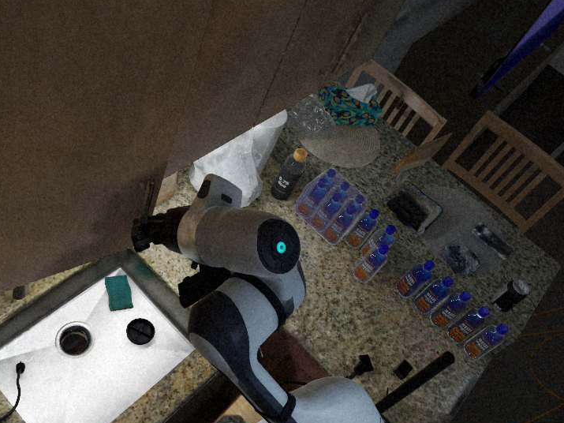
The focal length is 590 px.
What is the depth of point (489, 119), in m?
2.463
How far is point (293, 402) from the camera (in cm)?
81.2
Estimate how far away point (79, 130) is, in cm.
79.0
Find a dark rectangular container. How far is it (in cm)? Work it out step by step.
Position in the image: (423, 216)
Edges: (393, 190), (432, 224)
Size in the image = sqrt((432 - 393)^2 + (224 - 190)^2) = 52 px
Physical size: about 17.1 cm
Depth = focal length * physical size / size in the image = 590 * 17.1 / 52 = 194.0 cm
